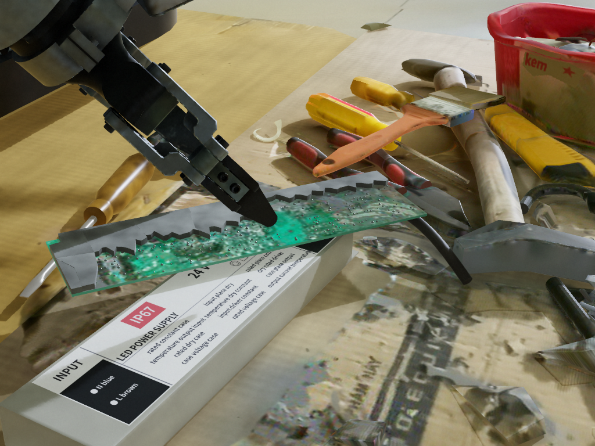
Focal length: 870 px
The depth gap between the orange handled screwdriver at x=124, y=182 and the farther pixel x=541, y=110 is 12.8 cm.
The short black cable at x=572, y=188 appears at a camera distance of 65.0 cm.
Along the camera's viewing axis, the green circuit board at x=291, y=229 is 52.8 cm out.
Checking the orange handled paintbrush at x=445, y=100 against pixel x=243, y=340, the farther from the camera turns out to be the orange handled paintbrush at x=445, y=100.
